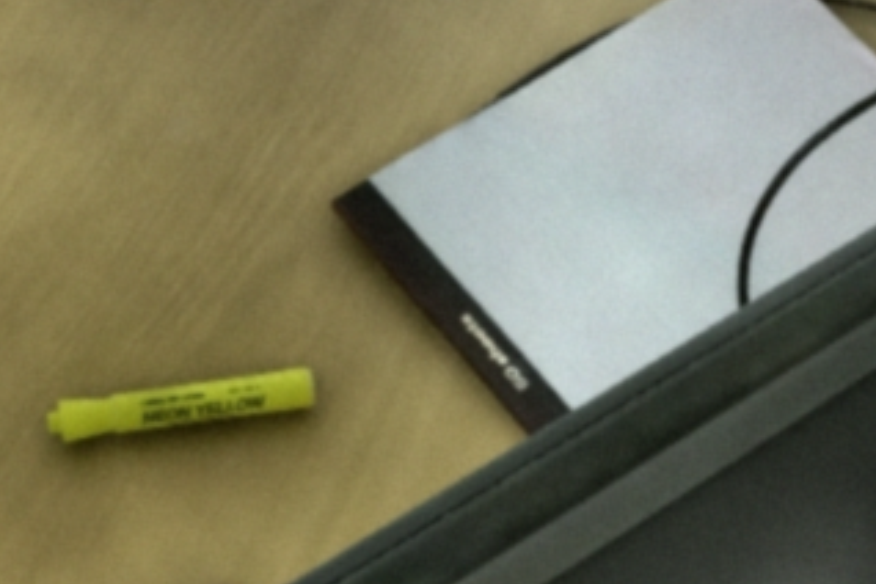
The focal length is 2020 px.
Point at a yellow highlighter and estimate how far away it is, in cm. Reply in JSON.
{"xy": [224, 392], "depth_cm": 91.5}
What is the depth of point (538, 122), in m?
1.014
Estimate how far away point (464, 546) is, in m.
0.326
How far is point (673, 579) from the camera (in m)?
0.394
